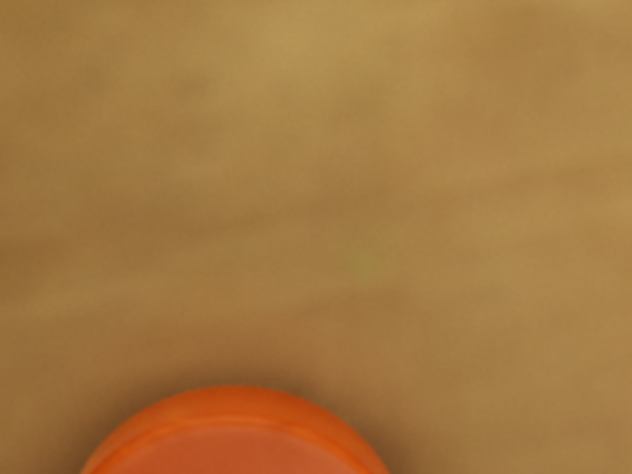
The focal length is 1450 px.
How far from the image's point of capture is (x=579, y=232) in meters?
0.15

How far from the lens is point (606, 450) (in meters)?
0.15

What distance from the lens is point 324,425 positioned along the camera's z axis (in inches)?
5.74

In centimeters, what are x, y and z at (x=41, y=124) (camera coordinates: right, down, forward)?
(-2.7, -1.1, 14.5)

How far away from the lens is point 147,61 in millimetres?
144

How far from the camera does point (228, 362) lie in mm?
151

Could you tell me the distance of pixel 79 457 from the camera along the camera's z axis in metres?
0.15

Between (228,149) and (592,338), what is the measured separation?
0.04m

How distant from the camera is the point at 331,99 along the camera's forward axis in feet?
0.48

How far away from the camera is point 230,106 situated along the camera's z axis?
0.14 meters

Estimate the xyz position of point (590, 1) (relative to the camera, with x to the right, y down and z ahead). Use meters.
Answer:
(0.027, -0.023, 0.144)

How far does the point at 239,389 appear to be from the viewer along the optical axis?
149 millimetres

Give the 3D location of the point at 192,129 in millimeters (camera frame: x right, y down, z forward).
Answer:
(-12, -11, 146)
